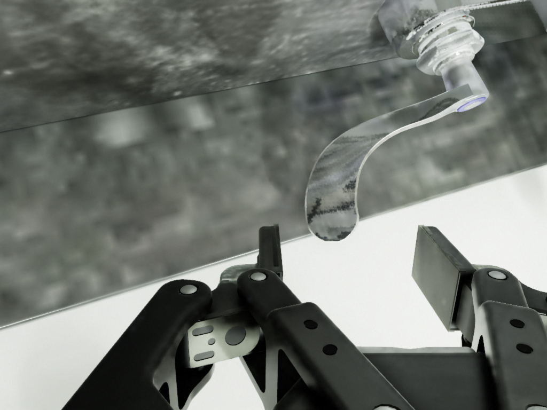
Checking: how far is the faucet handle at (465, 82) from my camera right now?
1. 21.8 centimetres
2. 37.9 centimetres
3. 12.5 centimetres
1
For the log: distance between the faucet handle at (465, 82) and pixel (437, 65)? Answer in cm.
1.7 centimetres
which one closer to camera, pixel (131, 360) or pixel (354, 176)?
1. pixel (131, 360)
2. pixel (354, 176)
1
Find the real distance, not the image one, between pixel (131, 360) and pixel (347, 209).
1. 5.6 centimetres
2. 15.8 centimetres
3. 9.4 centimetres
2
